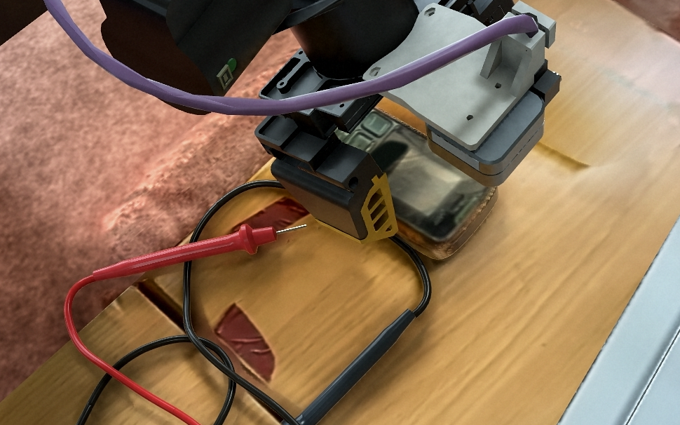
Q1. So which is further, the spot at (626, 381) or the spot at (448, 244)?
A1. The spot at (448, 244) lies farther out.

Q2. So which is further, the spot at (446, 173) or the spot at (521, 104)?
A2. The spot at (446, 173) lies farther out.

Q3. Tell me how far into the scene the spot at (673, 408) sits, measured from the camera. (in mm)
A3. Approximately 517 mm.

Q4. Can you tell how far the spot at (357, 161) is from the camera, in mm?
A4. Approximately 577 mm.

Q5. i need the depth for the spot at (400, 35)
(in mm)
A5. The depth is 568 mm.

